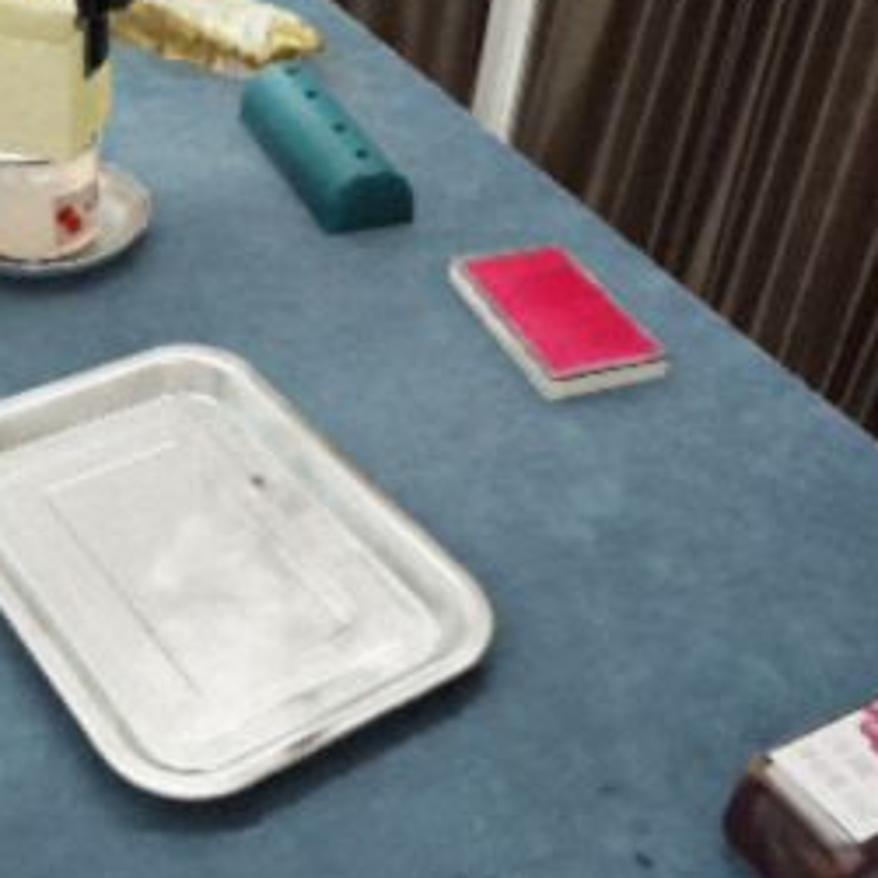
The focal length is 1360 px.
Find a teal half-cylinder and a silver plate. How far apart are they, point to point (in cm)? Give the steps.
Teal half-cylinder: at (334, 155), depth ≈ 86.0 cm
Silver plate: at (120, 190), depth ≈ 87.2 cm
Gap in the image plane ≈ 13.7 cm
Depth gap = 87.2 − 86.0 = 1.2 cm
Total distance = √(gap in the image plane² + depth gap²) = √(13.7² + 1.2²) = 13.8 cm
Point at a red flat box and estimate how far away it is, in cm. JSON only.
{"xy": [596, 355], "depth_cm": 74.3}
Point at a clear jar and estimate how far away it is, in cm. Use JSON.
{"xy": [54, 232], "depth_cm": 80.0}
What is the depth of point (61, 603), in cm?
60.0
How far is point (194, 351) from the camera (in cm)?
72.1
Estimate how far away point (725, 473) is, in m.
0.693
